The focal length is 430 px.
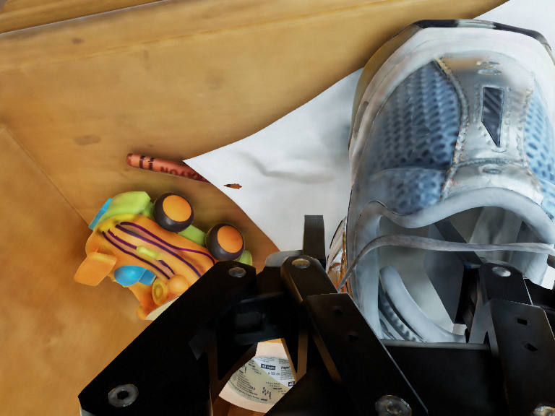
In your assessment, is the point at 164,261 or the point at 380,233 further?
the point at 164,261

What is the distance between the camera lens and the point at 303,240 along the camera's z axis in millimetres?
145

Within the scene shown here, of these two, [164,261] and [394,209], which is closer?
[394,209]

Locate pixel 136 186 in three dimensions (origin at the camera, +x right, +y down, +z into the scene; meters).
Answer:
(-0.101, -0.015, 0.310)

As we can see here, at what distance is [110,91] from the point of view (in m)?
0.25

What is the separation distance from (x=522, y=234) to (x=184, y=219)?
20.6 cm

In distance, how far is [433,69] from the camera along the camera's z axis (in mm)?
156

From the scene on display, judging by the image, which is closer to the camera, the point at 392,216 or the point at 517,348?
the point at 517,348

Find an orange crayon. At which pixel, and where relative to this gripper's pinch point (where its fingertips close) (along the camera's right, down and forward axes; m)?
(156, 162), offset (-0.116, -0.041, 0.106)

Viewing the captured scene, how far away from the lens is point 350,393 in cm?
7.6

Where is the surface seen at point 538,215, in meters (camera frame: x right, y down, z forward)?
(0.071, 0.002, 0.118)

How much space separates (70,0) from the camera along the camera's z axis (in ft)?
0.87

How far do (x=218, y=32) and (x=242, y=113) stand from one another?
4.6 centimetres

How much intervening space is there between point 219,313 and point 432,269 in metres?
0.09

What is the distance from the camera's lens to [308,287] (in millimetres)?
113

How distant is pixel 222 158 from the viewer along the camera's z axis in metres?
0.25

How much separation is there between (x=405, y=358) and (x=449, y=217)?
0.16 metres

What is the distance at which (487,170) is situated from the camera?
0.396ft
